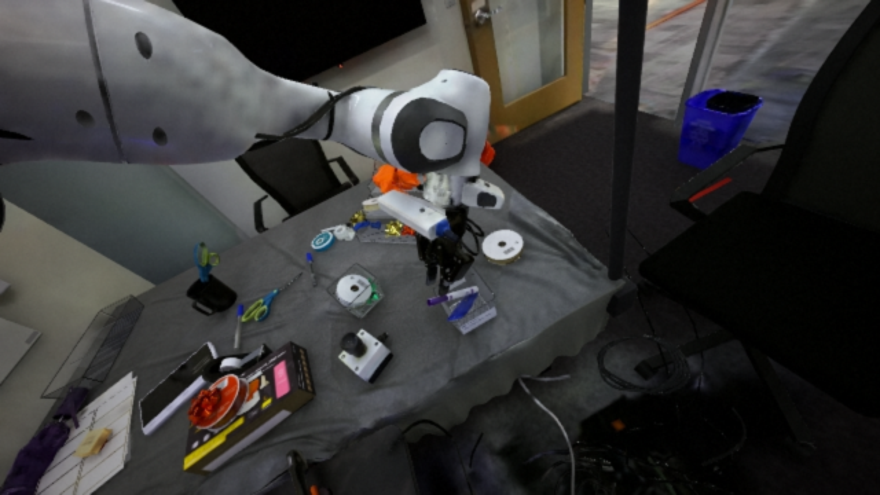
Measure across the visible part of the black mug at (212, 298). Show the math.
Actual size ≈ 12.7 cm
Edge pixels: (192, 284), (227, 309)
Size in the image = sqrt((227 - 192)^2 + (309 - 284)^2) = 43 px
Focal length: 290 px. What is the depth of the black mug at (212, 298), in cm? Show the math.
Distance = focal length * actual size / size in the image = 290 * 12.7 / 43 = 85.7 cm
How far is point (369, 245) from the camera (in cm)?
90.3
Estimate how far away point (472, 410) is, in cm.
115.4
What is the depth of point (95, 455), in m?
0.676
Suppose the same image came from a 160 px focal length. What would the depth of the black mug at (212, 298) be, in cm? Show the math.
Distance = focal length * actual size / size in the image = 160 * 12.7 / 43 = 47.3 cm
